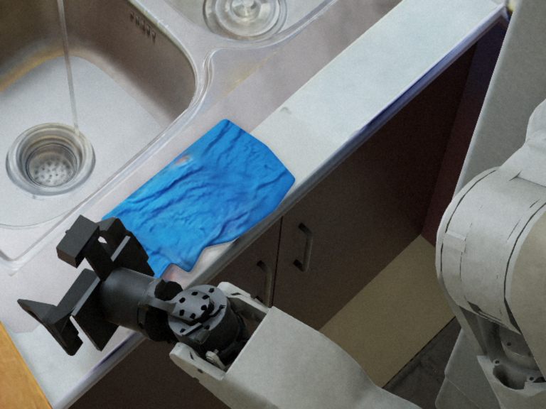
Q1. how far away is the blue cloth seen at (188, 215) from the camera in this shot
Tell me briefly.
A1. 1.77 metres, roughly.

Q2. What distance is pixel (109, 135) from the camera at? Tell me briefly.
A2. Depth: 2.03 metres.

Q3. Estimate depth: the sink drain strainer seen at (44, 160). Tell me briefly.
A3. Maybe 2.05 metres.

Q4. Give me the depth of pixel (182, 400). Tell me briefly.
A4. I'd estimate 2.12 metres.

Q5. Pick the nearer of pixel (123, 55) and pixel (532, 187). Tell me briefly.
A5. Pixel (532, 187), I think.

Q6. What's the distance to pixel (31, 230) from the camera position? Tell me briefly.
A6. The depth is 1.78 metres.

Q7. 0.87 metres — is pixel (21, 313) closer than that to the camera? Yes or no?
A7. No

